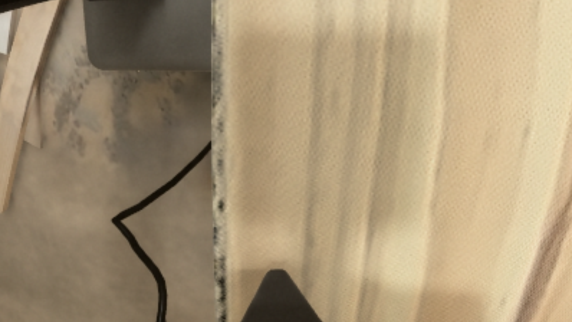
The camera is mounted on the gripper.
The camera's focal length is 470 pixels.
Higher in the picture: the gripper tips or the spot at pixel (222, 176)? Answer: the spot at pixel (222, 176)
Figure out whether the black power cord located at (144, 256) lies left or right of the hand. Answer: left
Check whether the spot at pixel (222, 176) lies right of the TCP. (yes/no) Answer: no
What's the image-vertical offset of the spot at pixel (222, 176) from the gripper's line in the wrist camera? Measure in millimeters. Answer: 27 mm up
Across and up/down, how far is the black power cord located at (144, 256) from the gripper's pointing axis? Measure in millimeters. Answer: 107 mm left, 164 mm down
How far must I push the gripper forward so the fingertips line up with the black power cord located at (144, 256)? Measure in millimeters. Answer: ~227 mm
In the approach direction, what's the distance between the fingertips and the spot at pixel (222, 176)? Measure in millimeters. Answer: ~9 mm
